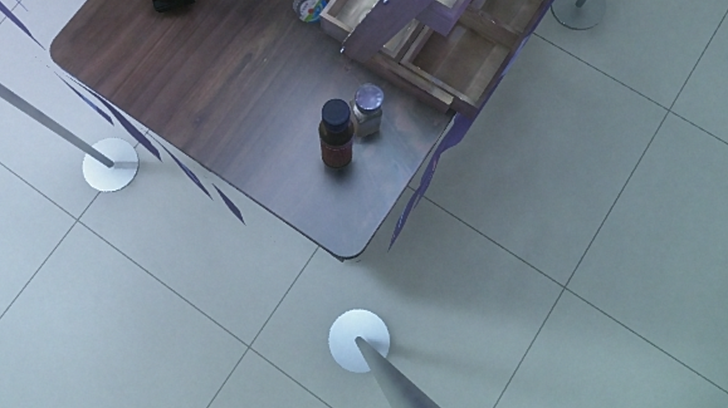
Q1. How much distance separates the camera from point <214, 23> (centimetres)?
A1. 90.8 cm

Q2. Depth-wise, which is further back, point <380, 101> or point <84, 15>?
A2. Point <84, 15>

Q3. Tell me the distance from the camera to point <141, 75>. Report lengths in centimetres.
A3. 88.7 cm

Q4. Point <136, 72> — depth (centimetres)?
A4. 88.8 cm

Q5. Give the depth of point <196, 138> relative to the camera. Report lengths in centimetres.
A5. 87.0 cm

Q6. Depth to point <254, 161>, please. Report lengths in centimetres.
A6. 86.6 cm

